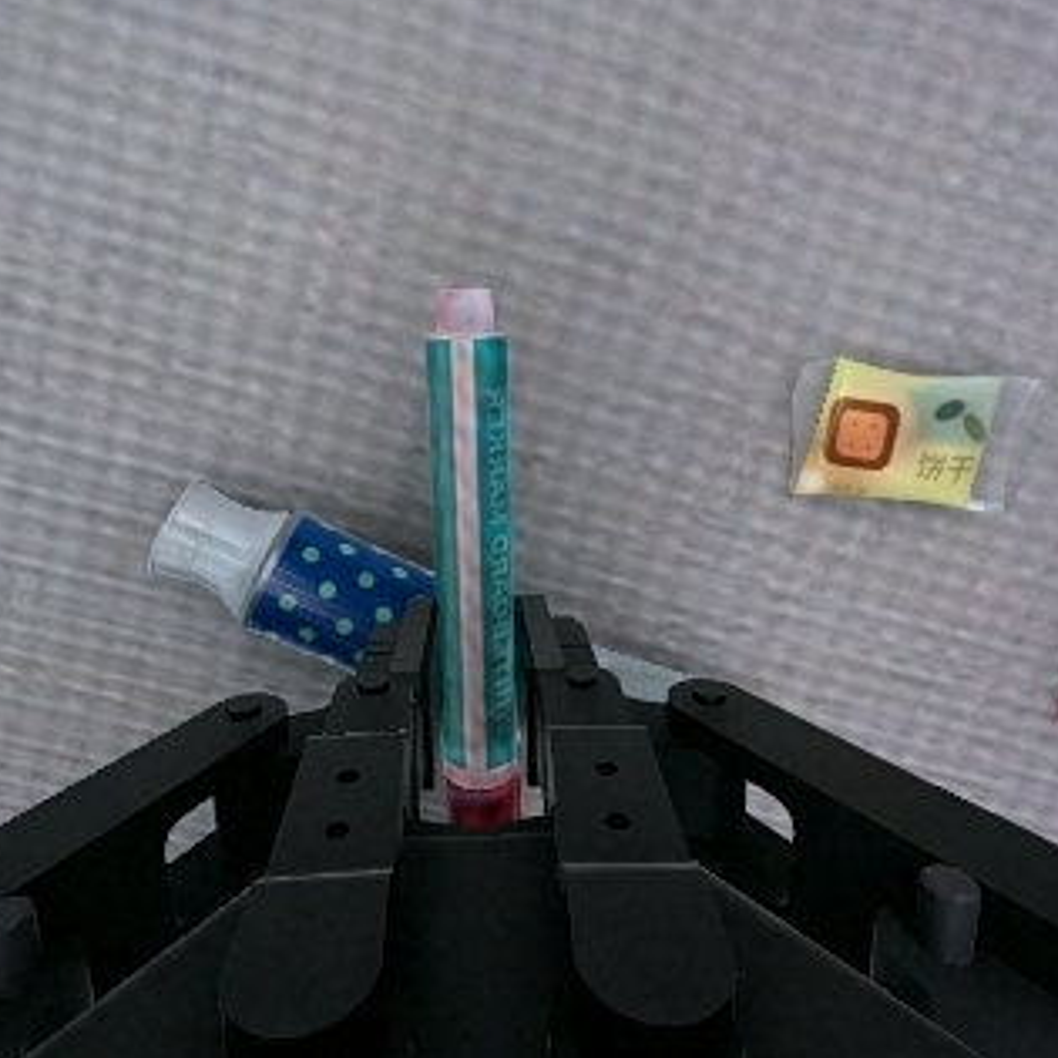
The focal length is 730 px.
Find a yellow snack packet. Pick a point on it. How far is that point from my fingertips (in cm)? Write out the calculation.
Where the fingertips would meet: pixel (478, 655), depth ~ 15.1 cm
Yellow snack packet: pixel (968, 414), depth ~ 21.7 cm
Forward = object depth - fingertip depth = 21.7 - 15.1 = 6.6 cm
Right of the fingertips ~ 14.5 cm
Down from the fingertips ~ -5.5 cm
Distance = sqrt(forward**2 + right**2 + down**2) = sqrt(6.6**2 + 14.5**2 + (-5.5)**2) = 16.9 cm
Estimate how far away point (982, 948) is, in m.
0.072
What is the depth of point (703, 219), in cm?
21.4
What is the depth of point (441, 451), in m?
0.139
